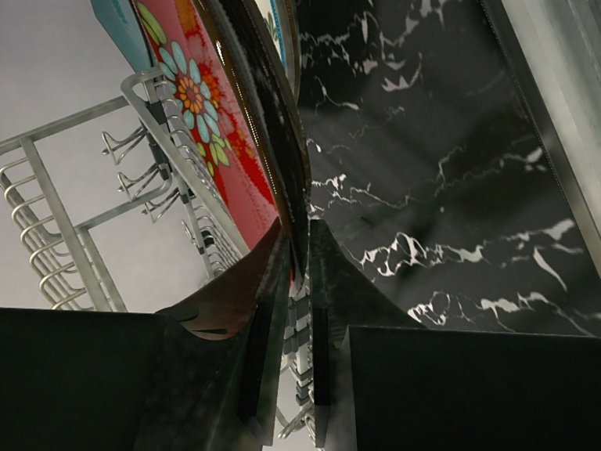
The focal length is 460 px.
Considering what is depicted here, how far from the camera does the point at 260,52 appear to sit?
114 mm

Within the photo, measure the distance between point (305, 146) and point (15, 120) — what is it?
792 millimetres

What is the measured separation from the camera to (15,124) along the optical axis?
2.484 ft

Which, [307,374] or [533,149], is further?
[307,374]

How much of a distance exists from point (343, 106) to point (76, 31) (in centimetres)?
68.8

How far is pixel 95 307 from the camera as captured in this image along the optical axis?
13.65 inches

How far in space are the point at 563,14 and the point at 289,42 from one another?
0.479ft

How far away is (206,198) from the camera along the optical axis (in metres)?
0.377

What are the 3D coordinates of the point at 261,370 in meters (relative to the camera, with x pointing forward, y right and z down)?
(0.079, -0.007, 0.025)

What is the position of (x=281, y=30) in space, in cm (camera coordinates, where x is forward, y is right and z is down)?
(26.4, -1.1, -11.2)

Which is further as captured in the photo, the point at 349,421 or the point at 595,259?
the point at 595,259

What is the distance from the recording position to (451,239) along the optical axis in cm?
27.7

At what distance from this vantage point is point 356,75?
284 millimetres

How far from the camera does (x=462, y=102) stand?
22.0cm

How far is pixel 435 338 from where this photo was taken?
0.033 m

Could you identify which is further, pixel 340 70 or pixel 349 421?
pixel 340 70

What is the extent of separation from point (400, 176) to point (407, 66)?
74mm
